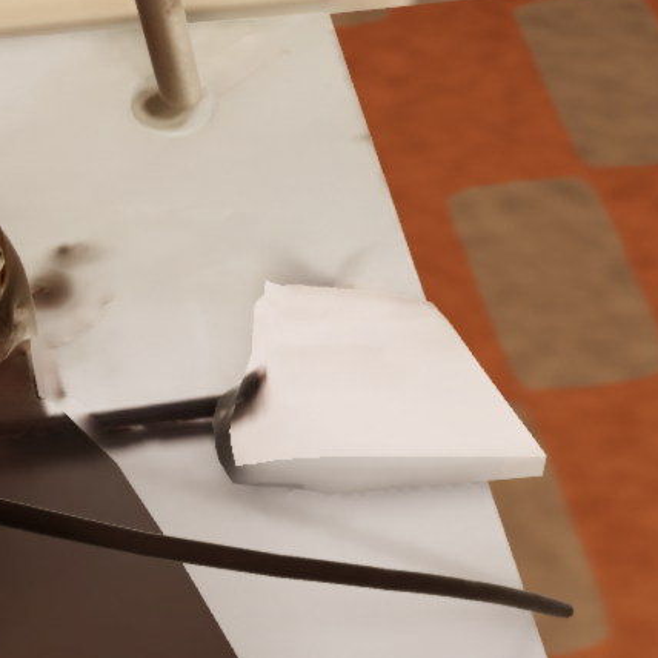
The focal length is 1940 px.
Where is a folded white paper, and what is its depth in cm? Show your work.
Position in the image: (422, 408)
Edge pixels: (238, 381), (511, 408)
Size in the image = sqrt((511 - 238)**2 + (408 - 381)**2) = 274 px
Real size ~ 7.1 cm
Depth = focal length * real size / size in the image = 1940 * 7.1 / 274 = 50.3 cm
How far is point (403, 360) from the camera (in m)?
0.496
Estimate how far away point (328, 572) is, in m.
0.388
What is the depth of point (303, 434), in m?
0.489
